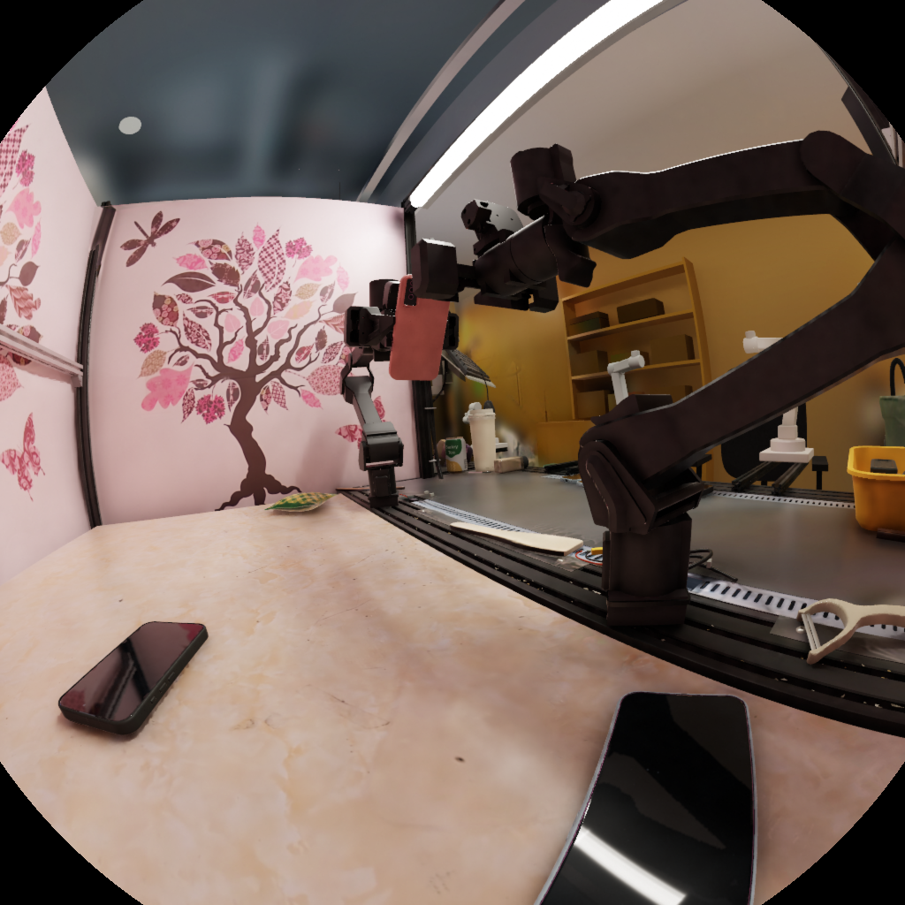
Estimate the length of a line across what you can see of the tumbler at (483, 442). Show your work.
Actual size ≈ 15.6 cm
Edges: (482, 419), (485, 469)
Size in the image = √((485 - 482)² + (469 - 419)²) = 50 px
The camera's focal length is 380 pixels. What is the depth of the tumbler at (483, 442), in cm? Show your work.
Distance from the camera = focal length × actual size / size in the image = 380 × 15.6 / 50 = 118.6 cm
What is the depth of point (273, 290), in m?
0.928
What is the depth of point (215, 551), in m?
0.498
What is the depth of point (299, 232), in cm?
93.1
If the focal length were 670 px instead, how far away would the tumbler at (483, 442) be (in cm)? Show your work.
Distance from the camera = focal length × actual size / size in the image = 670 × 15.6 / 50 = 209.0 cm
